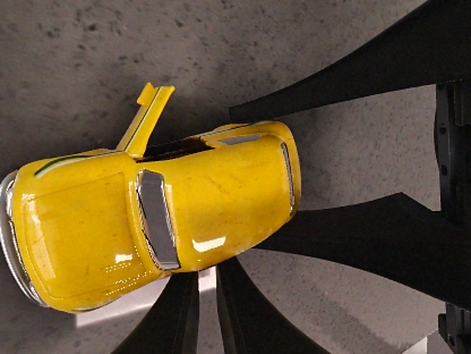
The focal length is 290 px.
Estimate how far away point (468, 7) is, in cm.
7.1
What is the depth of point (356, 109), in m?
0.17
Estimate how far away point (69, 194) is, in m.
0.07
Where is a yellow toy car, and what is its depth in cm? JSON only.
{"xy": [228, 195], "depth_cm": 7.8}
